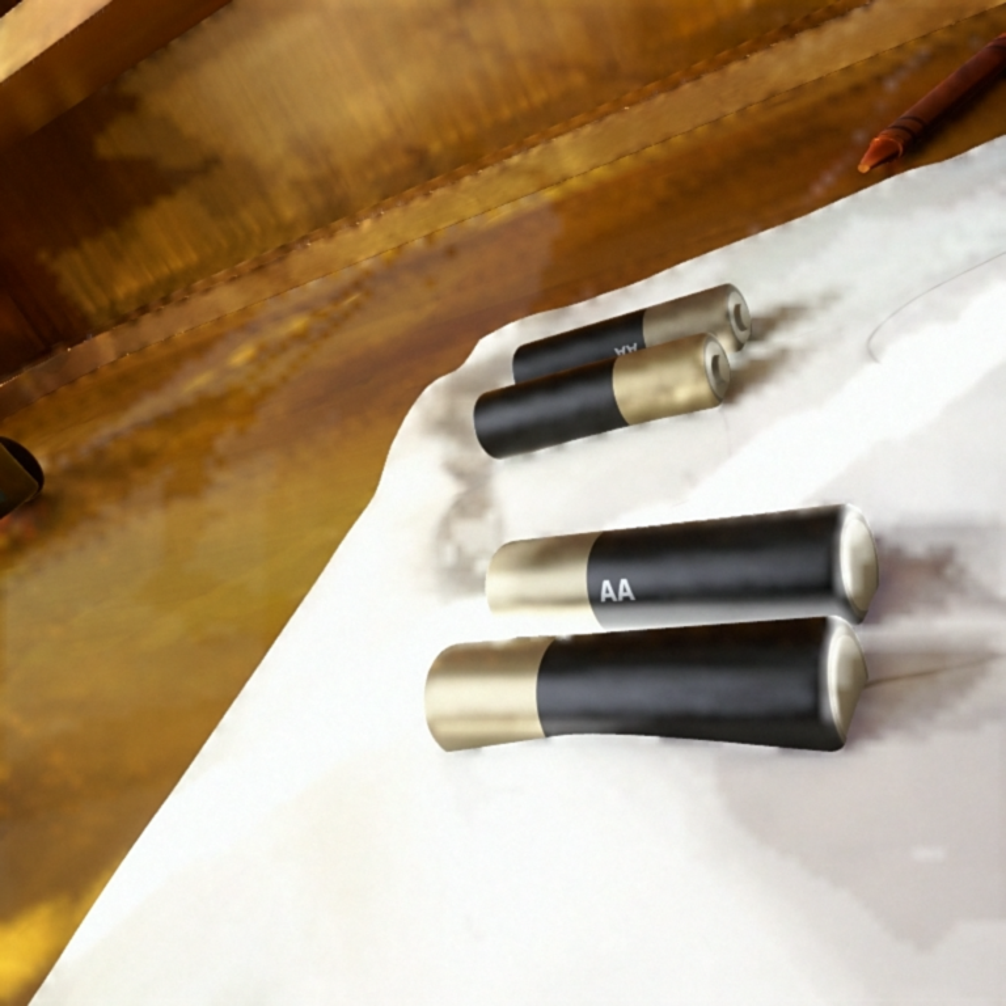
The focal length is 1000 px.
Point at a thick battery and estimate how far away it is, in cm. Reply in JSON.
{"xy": [806, 707], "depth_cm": 9.1}
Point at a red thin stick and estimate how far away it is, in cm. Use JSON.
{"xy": [962, 92], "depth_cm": 26.9}
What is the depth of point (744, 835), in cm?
8.6
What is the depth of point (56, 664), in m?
0.223
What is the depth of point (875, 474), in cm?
13.6
